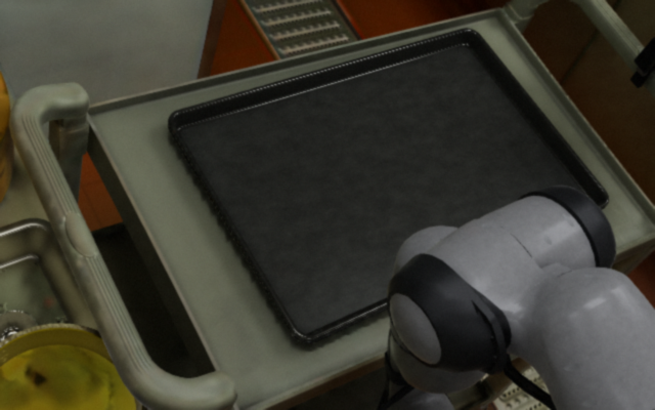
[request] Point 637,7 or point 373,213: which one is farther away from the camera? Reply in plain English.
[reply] As for point 637,7 and point 373,213, the farther away is point 637,7.
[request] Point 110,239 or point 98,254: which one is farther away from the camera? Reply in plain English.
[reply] As for point 110,239 and point 98,254, the farther away is point 110,239.
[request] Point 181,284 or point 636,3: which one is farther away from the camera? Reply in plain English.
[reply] As for point 181,284 and point 636,3, the farther away is point 636,3.
